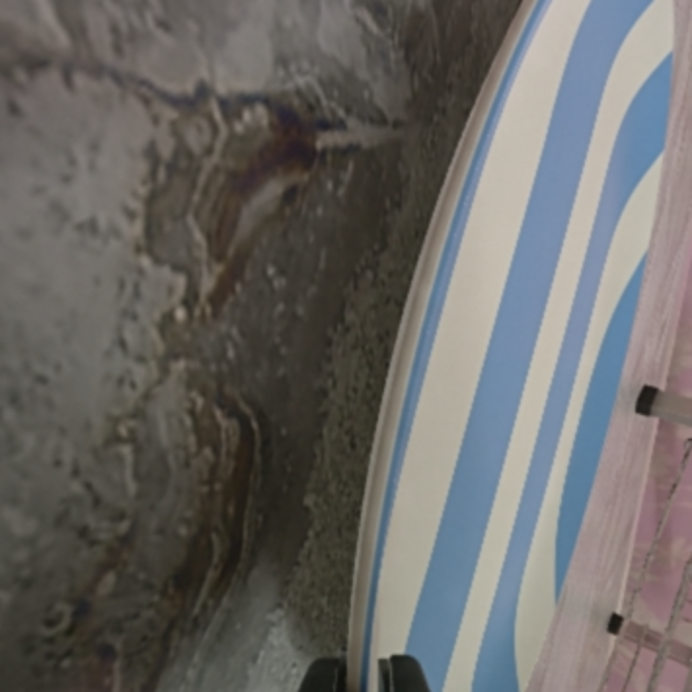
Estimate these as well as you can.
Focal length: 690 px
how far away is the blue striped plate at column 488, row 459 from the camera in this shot approximately 14.0 cm
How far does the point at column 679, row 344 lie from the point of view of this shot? approximately 50.1 cm
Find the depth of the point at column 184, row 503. approximately 8.9 cm
